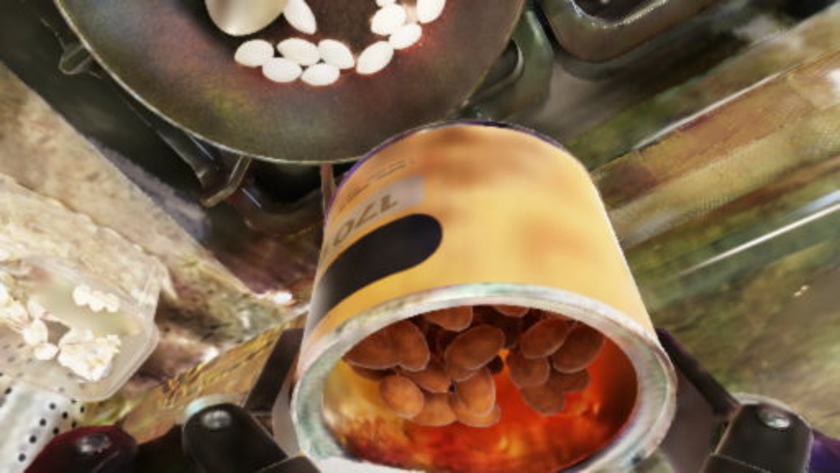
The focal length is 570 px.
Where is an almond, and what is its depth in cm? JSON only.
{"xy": [543, 403], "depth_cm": 15.1}
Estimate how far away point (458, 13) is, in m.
0.27
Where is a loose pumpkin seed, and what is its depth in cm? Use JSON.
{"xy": [384, 15], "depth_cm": 27.4}
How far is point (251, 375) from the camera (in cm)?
46.7
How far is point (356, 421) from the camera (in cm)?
15.7
